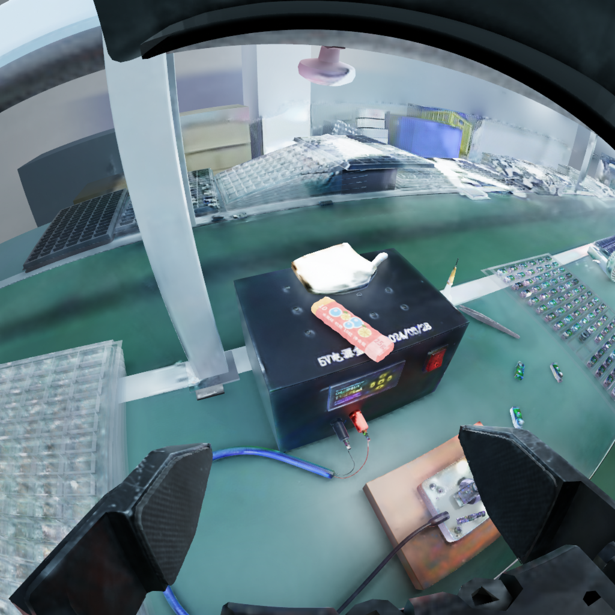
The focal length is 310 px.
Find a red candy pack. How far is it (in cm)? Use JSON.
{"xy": [367, 337], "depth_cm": 24.0}
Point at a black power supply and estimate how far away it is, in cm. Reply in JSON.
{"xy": [298, 400], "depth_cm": 23.6}
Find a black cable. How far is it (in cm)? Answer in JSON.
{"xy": [433, 522], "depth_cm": 19.8}
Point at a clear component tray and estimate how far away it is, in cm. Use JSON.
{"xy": [525, 280], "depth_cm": 51.3}
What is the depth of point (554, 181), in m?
1.053
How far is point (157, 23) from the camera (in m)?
0.012
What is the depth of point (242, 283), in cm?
30.8
